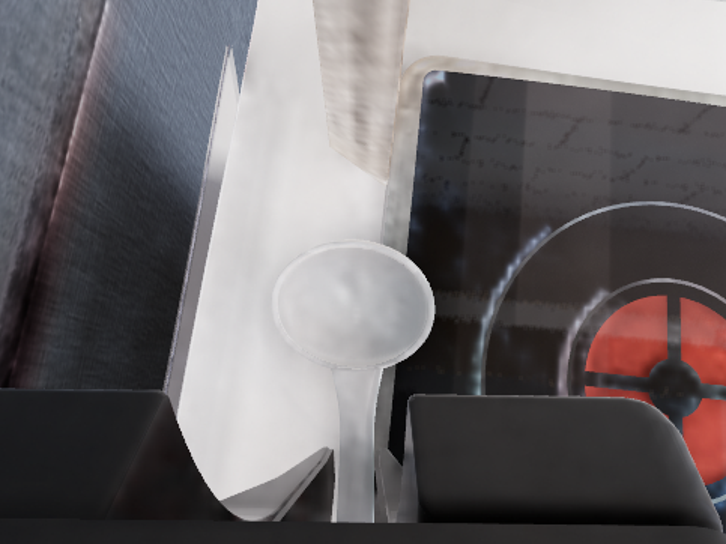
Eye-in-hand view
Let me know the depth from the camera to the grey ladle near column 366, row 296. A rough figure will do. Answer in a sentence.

Looking through the camera, the grey ladle near column 366, row 296 is about 17cm away.

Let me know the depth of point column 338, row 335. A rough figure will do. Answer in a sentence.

Looking through the camera, point column 338, row 335 is about 17cm away.

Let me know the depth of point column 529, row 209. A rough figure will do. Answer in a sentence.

Looking through the camera, point column 529, row 209 is about 19cm away.

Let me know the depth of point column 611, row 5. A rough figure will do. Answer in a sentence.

Looking through the camera, point column 611, row 5 is about 21cm away.

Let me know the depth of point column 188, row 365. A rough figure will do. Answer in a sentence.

Looking through the camera, point column 188, row 365 is about 19cm away.

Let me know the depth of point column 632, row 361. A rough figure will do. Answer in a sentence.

Looking through the camera, point column 632, row 361 is about 18cm away.

